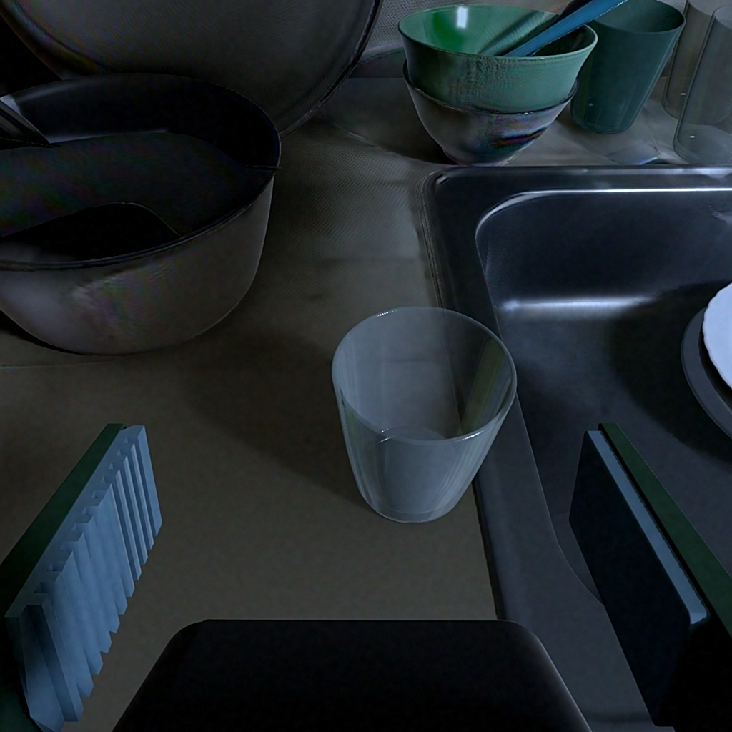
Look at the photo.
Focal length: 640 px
Can you tell me which is farther away, the clear drinking glass @ column 437, row 375 or the spot at column 589, row 706?
=> The clear drinking glass @ column 437, row 375, by depth.
Of the spot at column 487, row 515 and the blue-green spatula @ column 587, row 15, which is a longer way from the camera?
=> I think the blue-green spatula @ column 587, row 15.
Tell me if the patterned bowl @ column 495, row 148 is beyond 50 in from the camera.
=> nope
How much extra depth does the spot at column 210, row 80 have over the spot at column 161, row 211?
=> I'd say 5.3 in.
What's the depth of the spot at column 517, row 382 in this frame?
=> 21.8 in or so.
